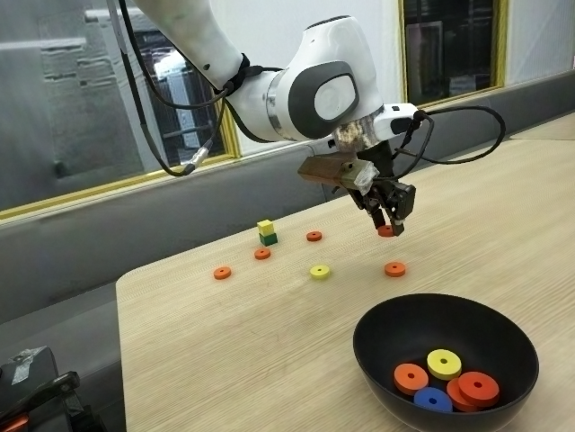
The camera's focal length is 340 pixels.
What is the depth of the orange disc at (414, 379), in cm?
36.0
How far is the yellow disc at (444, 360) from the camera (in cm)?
39.9
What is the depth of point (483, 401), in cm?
33.0
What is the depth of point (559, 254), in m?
0.576
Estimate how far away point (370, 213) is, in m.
0.620
